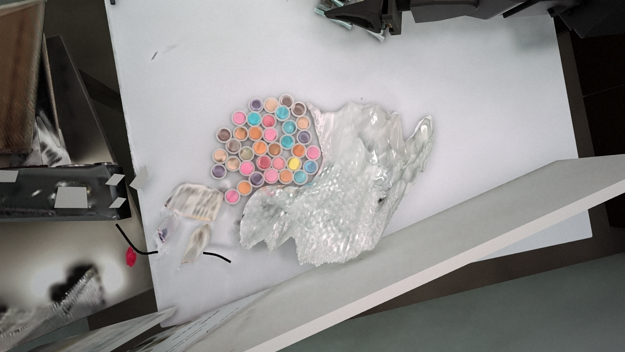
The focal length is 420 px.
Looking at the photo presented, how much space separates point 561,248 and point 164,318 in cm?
145.9

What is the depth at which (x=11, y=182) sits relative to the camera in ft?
1.994

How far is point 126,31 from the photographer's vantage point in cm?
66.2

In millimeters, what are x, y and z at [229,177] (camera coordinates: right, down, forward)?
(-134, 2, 674)

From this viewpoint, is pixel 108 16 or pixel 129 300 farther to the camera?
pixel 129 300

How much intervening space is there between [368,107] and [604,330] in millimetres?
858

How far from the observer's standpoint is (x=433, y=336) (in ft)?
3.872

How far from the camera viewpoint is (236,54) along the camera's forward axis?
68.0 cm

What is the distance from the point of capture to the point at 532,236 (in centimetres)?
72.7

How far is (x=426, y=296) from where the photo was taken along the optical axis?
147.6cm

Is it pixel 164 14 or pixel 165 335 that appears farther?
pixel 164 14

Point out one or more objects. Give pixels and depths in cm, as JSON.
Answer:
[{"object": "flat off-white slab", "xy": [203, 206], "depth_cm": 66.4}, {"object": "printed sheet", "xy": [198, 329], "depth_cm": 58.2}, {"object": "clear bubble wrap bag", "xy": [367, 162], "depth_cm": 66.8}]

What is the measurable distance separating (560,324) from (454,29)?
84.5 cm

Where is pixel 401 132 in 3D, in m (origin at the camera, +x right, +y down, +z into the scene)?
(0.147, -0.072, 0.691)

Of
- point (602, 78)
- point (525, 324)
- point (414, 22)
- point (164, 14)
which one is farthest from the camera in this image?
point (602, 78)

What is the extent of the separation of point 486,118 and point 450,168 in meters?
0.109

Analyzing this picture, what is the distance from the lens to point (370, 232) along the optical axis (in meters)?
0.626

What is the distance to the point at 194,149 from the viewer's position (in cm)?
66.9
